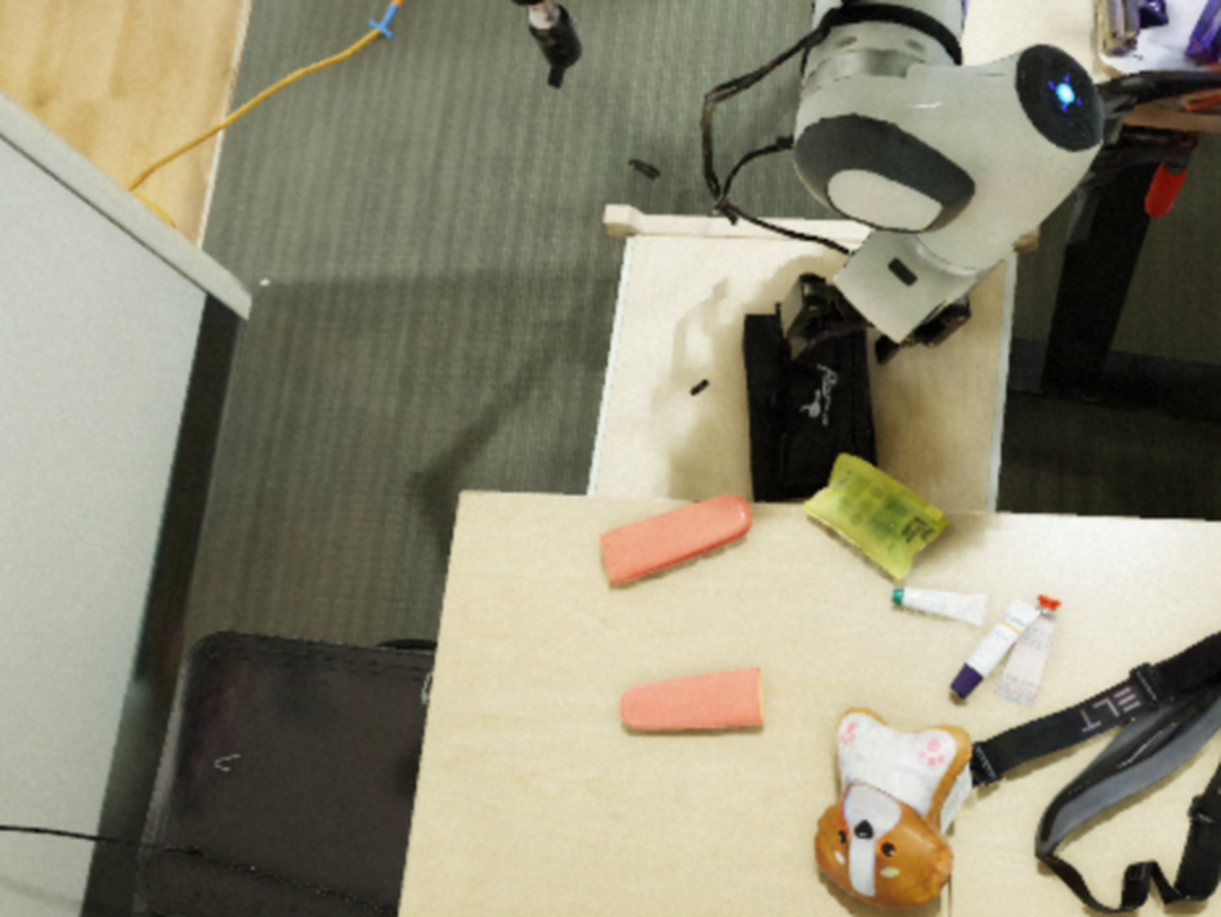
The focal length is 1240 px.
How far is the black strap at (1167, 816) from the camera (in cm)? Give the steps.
True size ~ 15.3 cm
Edges: (1108, 689), (1205, 898)
Apparent size = sqrt((1205 - 1108)**2 + (898 - 689)**2) = 230 px
Distance = focal length * true size / apparent size = 1240 * 15.3 / 230 = 82.5 cm
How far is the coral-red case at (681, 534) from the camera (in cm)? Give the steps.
True size ~ 11.9 cm
Edges: (605, 560), (751, 511)
Apparent size = sqrt((751 - 605)**2 + (560 - 511)**2) = 154 px
Distance = focal length * true size / apparent size = 1240 * 11.9 / 154 = 95.8 cm
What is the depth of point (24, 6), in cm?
223.4
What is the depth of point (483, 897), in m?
0.930
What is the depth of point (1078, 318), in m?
1.422
